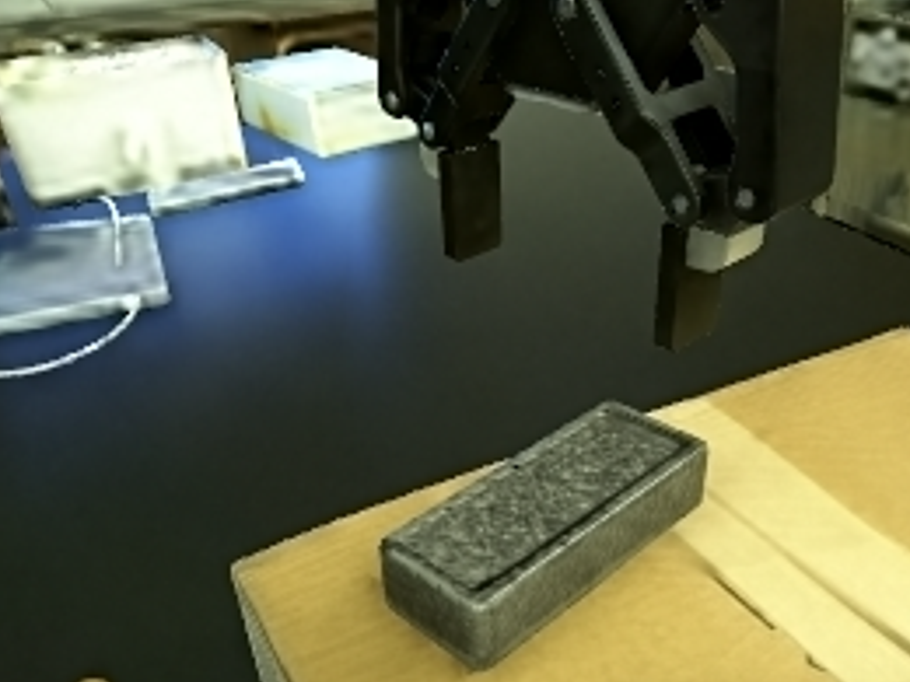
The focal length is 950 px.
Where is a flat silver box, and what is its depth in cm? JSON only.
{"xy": [33, 267], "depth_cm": 128.1}
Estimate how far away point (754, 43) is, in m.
0.207
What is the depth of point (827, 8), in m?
0.210
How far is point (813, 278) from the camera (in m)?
1.185
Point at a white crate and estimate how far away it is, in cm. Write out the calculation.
Position in the image: (141, 99)
Edges: (7, 138), (233, 97)
Span in the image = √((233 - 7)² + (138 - 97)²) = 230 px
Real span ≈ 35.6 cm
Distance = focal length × real span / span in the image = 950 × 35.6 / 230 = 147.0 cm
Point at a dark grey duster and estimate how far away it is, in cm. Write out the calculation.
Position in the image: (530, 505)
Edges: (502, 465), (594, 587)
Span in the image = √((594 - 502)² + (587 - 465)²) = 153 px
Real span ≈ 5.6 cm
Distance = focal length × real span / span in the image = 950 × 5.6 / 153 = 34.8 cm
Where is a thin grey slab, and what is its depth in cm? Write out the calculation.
Position in the image: (281, 169)
Edges: (150, 204), (300, 171)
Span in the image = √((300 - 150)² + (204 - 171)²) = 154 px
Real span ≈ 25.4 cm
Distance = focal length × real span / span in the image = 950 × 25.4 / 154 = 156.7 cm
